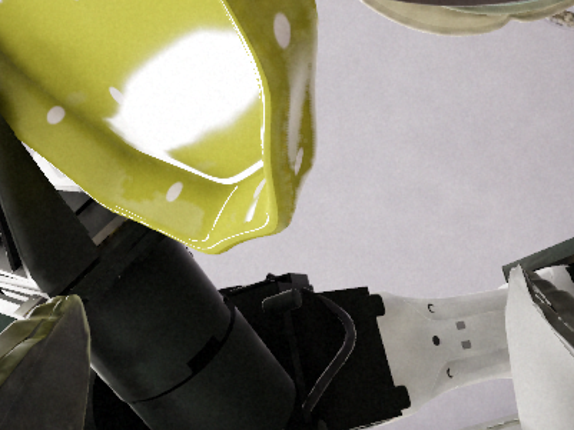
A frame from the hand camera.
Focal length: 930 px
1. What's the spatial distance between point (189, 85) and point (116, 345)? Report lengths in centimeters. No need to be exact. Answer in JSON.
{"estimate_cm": 16}
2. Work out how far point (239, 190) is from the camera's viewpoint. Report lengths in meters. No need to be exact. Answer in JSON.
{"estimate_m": 0.24}
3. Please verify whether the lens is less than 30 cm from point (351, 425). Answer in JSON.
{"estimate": false}
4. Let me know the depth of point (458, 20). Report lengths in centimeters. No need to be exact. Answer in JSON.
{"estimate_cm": 54}
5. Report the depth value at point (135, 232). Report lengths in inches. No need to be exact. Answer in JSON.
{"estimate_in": 13}
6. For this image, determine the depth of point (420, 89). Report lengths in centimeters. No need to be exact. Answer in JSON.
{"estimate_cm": 82}
